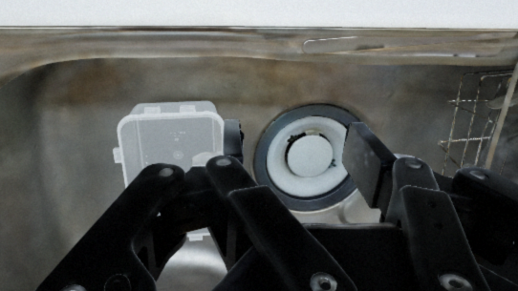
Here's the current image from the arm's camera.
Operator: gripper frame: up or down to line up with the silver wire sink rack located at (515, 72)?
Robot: down
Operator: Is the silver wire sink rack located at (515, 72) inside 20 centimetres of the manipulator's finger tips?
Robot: No.
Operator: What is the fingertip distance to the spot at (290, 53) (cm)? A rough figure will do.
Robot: 14
